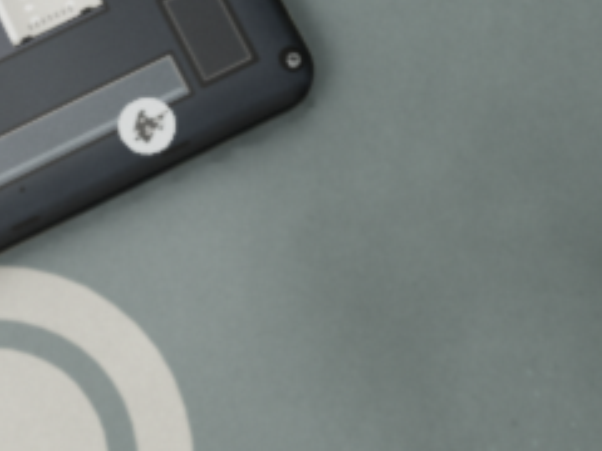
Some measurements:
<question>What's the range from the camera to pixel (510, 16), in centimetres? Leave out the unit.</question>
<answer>22.3</answer>
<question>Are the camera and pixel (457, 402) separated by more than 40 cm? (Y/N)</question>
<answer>N</answer>
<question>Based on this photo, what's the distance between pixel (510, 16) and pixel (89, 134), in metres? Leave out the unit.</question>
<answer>0.083</answer>
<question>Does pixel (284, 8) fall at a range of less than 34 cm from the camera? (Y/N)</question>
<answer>Y</answer>
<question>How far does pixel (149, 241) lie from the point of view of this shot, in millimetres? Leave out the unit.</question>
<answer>210</answer>
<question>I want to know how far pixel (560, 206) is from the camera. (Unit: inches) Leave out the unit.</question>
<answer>8.5</answer>
